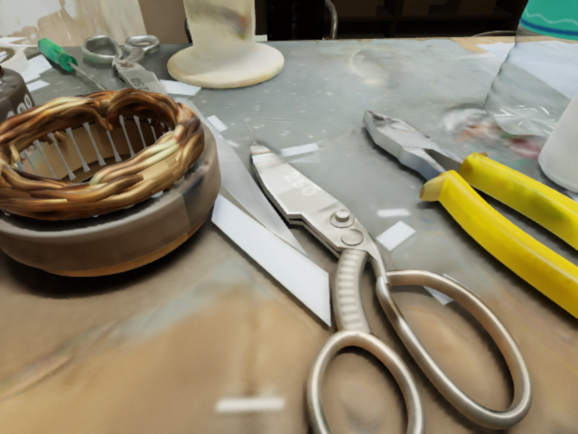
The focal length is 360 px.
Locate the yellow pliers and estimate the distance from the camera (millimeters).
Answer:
(487,231), 202 millimeters

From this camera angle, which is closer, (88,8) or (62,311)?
(62,311)

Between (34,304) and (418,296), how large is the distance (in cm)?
20.5

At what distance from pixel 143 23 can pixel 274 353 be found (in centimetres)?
133.9

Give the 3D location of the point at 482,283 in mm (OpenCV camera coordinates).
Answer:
(106, 36, 196)

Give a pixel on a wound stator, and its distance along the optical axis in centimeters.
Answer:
(118,212), 17.6 centimeters

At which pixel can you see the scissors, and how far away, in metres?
(327, 220), 0.217 metres

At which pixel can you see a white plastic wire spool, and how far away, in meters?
[222,67], 0.384 meters

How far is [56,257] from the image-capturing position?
174mm

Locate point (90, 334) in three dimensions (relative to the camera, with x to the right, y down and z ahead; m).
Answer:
(-0.099, 0.059, 0.179)

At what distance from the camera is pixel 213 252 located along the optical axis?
0.714 ft

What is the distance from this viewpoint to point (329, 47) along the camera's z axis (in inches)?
18.64

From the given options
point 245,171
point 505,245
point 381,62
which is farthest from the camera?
point 381,62

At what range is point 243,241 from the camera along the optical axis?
0.707 feet

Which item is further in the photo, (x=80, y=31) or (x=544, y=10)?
(x=80, y=31)

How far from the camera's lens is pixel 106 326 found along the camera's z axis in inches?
7.16

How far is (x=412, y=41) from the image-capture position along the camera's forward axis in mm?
488

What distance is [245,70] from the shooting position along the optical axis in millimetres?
385

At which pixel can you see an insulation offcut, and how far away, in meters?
(265, 250), 0.210 meters

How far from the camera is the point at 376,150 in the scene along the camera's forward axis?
293 mm

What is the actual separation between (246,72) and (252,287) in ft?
0.882

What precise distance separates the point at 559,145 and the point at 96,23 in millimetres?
1053
